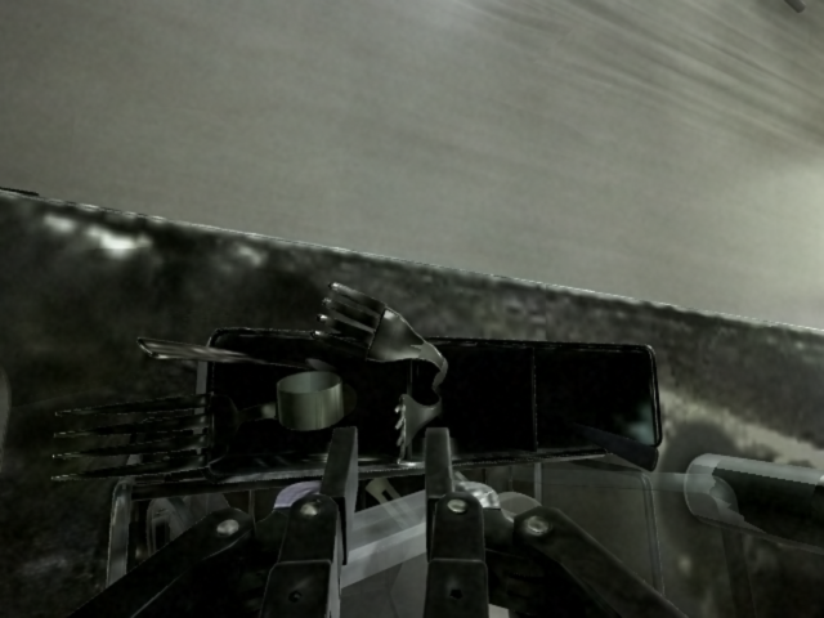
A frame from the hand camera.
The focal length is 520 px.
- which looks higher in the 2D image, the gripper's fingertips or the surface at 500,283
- the surface at 500,283
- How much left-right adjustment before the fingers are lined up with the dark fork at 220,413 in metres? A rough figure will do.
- left by 0.07 meters
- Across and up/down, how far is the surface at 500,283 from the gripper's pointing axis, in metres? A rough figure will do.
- right by 0.09 meters; down by 0.02 meters
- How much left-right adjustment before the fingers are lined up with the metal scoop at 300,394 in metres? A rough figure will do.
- left by 0.05 meters
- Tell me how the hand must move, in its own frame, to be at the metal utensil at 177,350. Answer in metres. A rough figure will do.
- left by 0.07 meters; up by 0.03 meters; forward by 0.01 meters
